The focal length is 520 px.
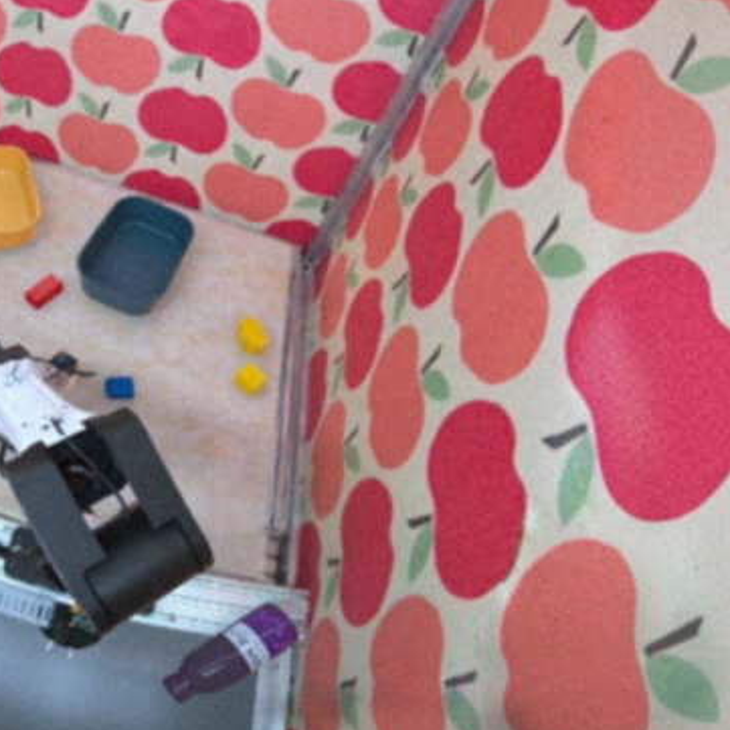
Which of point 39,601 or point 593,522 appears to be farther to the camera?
point 39,601

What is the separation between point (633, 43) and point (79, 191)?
39.09 inches

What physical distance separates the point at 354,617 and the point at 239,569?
20.6 cm

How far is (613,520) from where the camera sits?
31.9 centimetres

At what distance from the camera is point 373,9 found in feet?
2.379

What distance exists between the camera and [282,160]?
3.182 ft

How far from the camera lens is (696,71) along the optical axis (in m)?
0.288

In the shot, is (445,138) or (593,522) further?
(445,138)

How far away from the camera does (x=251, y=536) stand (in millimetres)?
729

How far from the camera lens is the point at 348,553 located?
2.082 feet

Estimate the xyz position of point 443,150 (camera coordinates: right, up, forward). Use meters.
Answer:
(0.119, 0.296, 0.680)

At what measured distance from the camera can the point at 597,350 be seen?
14.34 inches

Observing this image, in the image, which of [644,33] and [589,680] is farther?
[644,33]

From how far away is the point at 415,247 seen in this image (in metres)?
0.694

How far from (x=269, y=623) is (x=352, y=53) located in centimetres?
90.6

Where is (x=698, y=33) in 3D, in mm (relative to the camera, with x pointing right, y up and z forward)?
(273, 229, 282)

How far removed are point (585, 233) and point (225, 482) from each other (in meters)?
0.602
